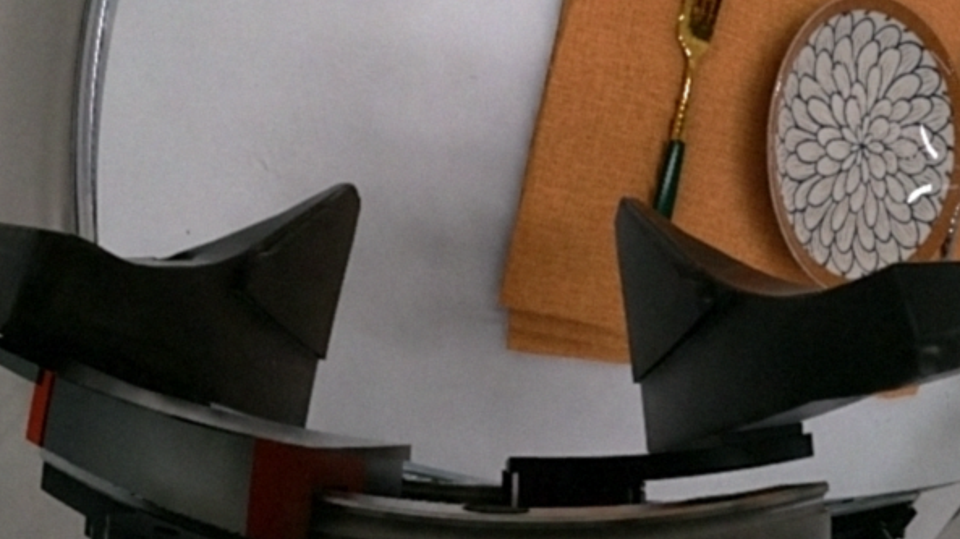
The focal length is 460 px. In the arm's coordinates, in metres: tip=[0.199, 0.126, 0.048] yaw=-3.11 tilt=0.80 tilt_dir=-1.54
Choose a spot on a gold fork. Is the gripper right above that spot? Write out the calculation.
Gold fork: at (688, 33)
Spot straight below the gripper: (499, 148)
Offset right in the image: about 0.109 m
Offset up in the image: about 0.077 m
Image right, in the arm's axes = (cos(yaw), sin(yaw)) = (cos(-3.11), sin(-3.11)) = (-1.000, -0.032)
Image up, in the arm's axes = (-sin(yaw), cos(yaw)) = (0.032, -1.000)
Move = offset right * image right + offset up * image up = 0.109 * (-1.000, -0.032) + 0.077 * (0.032, -1.000) = (-0.107, -0.080) m
Target = tip + move = (0.199, 0.126) + (-0.107, -0.080) = (0.092, 0.046) m
Distance to move = sqrt((-0.107)^2 + (-0.080)^2) = 0.134 m
Lined up (within 0.02 m)? 0.134 >= 0.02, so no
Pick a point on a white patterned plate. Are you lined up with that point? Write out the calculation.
White patterned plate: at (841, 118)
Spot straight below the gripper: (499, 148)
Offset right in the image: about 0.230 m
Offset up in the image: about 0.038 m
Image right, in the arm's axes = (cos(yaw), sin(yaw)) = (cos(-3.11), sin(-3.11)) = (-1.000, -0.032)
Image up, in the arm's axes = (-sin(yaw), cos(yaw)) = (0.032, -1.000)
Move = offset right * image right + offset up * image up = 0.230 * (-1.000, -0.032) + 0.038 * (0.032, -1.000) = (-0.229, -0.045) m
Target = tip + move = (0.199, 0.126) + (-0.229, -0.045) = (-0.030, 0.081) m
Distance to move = sqrt((-0.229)^2 + (-0.045)^2) = 0.233 m
Lined up (within 0.02 m)? 0.233 >= 0.02, so no
